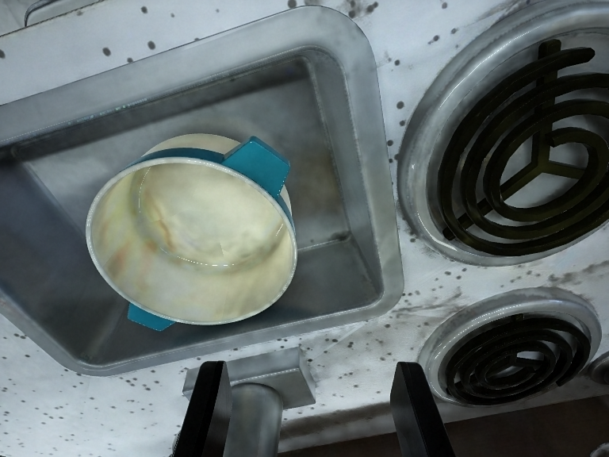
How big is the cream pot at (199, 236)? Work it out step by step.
Physical size ≈ 12.0 cm
Opposite edges: (86, 240), (293, 222)
Size in the image = √((293 − 86)² + (240 − 222)²) = 208 px
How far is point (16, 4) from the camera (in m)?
0.573
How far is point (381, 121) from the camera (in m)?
0.151
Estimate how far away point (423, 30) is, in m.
0.133
